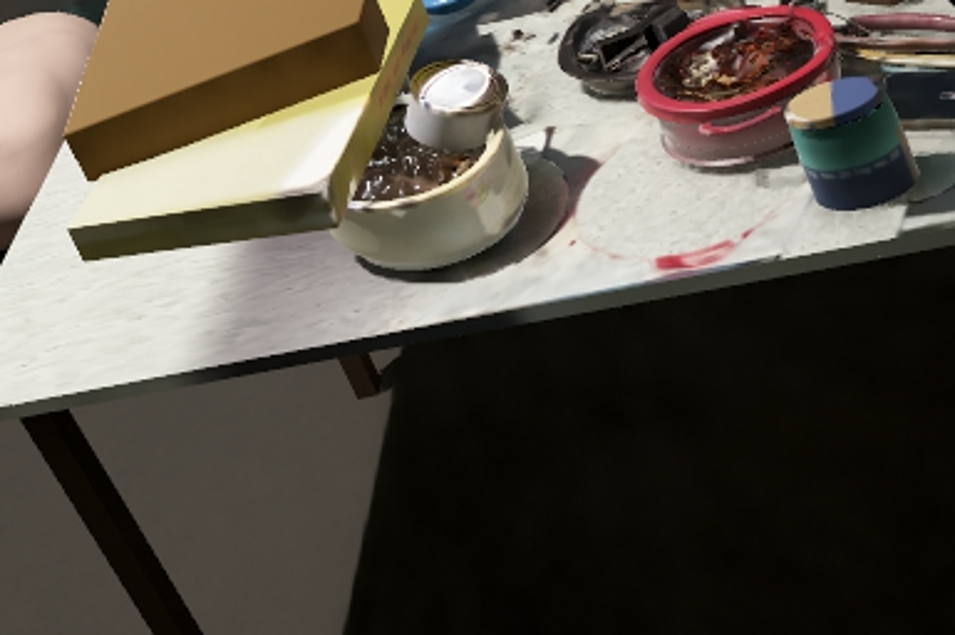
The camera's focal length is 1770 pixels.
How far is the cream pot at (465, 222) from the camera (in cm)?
171.3
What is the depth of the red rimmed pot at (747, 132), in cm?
160.3
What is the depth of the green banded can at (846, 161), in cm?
145.6
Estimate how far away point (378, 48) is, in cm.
176.4
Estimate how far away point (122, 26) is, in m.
1.937
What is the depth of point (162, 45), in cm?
185.3
